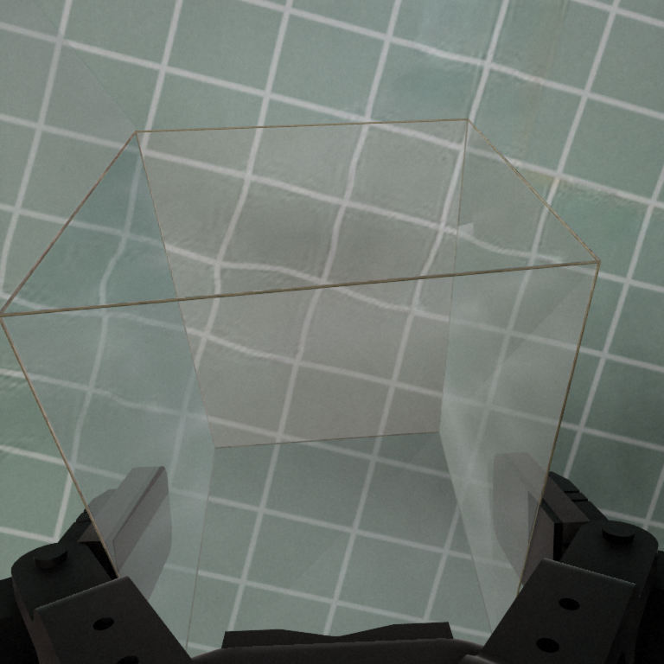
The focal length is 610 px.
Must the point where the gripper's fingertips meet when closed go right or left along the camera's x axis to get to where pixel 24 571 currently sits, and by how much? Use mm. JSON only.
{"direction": "left", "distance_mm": 49}

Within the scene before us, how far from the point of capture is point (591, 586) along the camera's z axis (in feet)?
0.27

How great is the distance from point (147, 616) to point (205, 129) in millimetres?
110

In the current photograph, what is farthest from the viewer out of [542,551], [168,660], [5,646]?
[542,551]

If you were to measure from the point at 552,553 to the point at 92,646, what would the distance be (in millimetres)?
78

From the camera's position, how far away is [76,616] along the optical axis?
0.08 metres

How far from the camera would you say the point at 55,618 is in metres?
0.08

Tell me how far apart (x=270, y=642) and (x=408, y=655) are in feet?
0.06

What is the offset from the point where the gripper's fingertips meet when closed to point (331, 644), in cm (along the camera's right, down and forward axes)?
(0.0, 0.2, -7.0)

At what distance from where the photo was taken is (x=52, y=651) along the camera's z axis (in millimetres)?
74

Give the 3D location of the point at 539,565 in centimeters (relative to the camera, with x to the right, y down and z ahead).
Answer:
(2.9, 3.3, 8.6)

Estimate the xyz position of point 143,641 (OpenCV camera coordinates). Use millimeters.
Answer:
(-23, 37, 73)

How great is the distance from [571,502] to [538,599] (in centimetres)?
4.3

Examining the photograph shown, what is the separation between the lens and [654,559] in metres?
0.10

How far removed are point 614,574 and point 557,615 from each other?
22mm

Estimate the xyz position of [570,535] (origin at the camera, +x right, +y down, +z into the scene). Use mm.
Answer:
(43, 36, 110)

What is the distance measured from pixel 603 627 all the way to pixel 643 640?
34 mm

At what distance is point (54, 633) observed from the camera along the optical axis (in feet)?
0.25

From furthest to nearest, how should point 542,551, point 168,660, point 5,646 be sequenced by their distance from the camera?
point 542,551
point 5,646
point 168,660

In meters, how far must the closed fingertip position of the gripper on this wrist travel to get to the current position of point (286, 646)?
0.07

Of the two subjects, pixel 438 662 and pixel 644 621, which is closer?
pixel 438 662

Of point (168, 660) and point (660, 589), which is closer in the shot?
point (168, 660)

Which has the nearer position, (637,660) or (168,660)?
(168,660)

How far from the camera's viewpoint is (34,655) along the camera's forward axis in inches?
3.83

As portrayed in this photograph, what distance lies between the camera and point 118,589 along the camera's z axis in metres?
0.08

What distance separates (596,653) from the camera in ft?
0.23
